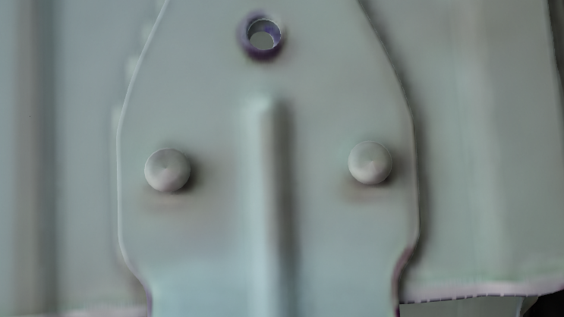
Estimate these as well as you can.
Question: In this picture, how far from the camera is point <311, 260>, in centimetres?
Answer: 11.3 cm

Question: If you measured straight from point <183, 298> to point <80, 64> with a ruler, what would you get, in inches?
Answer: 1.7 in

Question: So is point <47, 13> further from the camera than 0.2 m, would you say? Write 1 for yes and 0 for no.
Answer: 0

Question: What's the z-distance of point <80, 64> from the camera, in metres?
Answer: 0.118 m

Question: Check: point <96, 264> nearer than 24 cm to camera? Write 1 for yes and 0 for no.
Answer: 1

